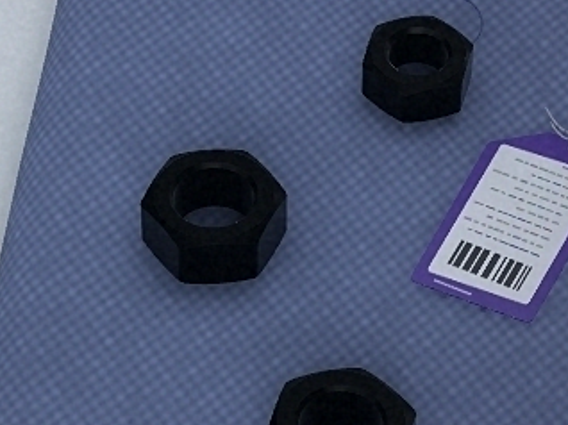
Q: Work out how far the spot at 533,11 is from the camera's viewpoint. (Unit: m)
A: 1.67
Q: Is the small black nut located at 397,86 less than 2.5 meters from the camera? Yes or no?
A: Yes
Q: Need depth of the spot at 518,68 from the camera. (Unit: m)
A: 1.65
Q: Report the point-to-point distance between the spot at 65,363 and the small black nut located at 397,86. (Unit: m)
A: 0.20
Q: Along the viewing direction, how far away is the spot at 304,68 in m?
A: 1.65
